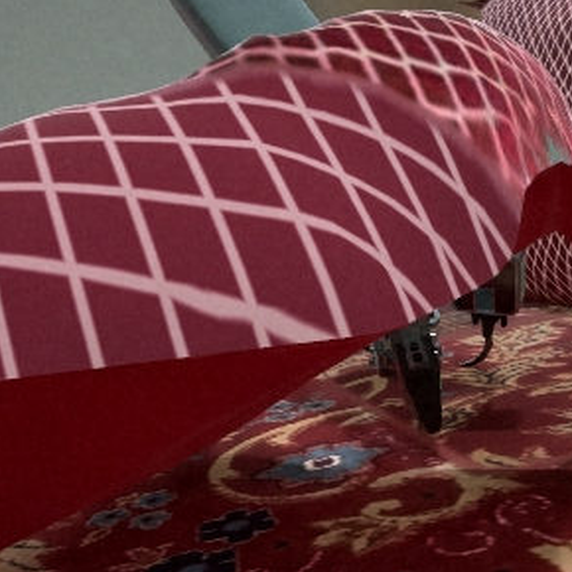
What's the difference between how far the point at x=436, y=168 is and how far the point at x=336, y=334 is from the camera in meters?
Answer: 0.052
distance the red cushion at x=247, y=265 and the point at x=273, y=330
I need it in meters.
Answer: 0.019
Would the red cushion at x=247, y=265 be more than 0.3 m from the camera in this shot? Return a boolean.
Answer: false
